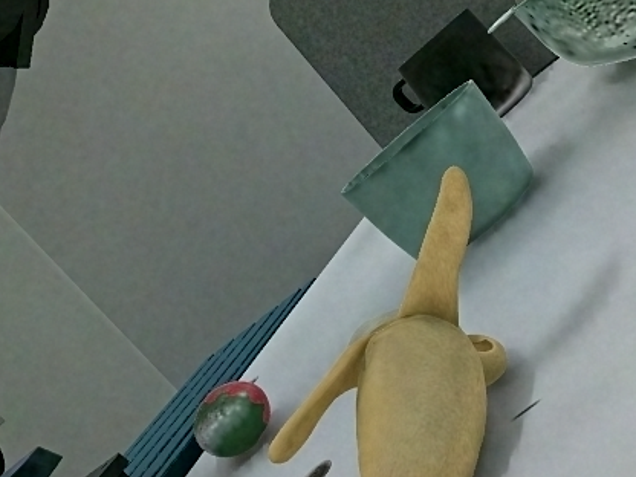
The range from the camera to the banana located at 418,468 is 23.5 centimetres.
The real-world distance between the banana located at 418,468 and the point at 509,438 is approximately 4.3 centimetres.
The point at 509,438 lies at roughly 26.0 centimetres from the camera.
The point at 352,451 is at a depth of 36.0 centimetres.
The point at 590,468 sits 21.1 centimetres from the camera.
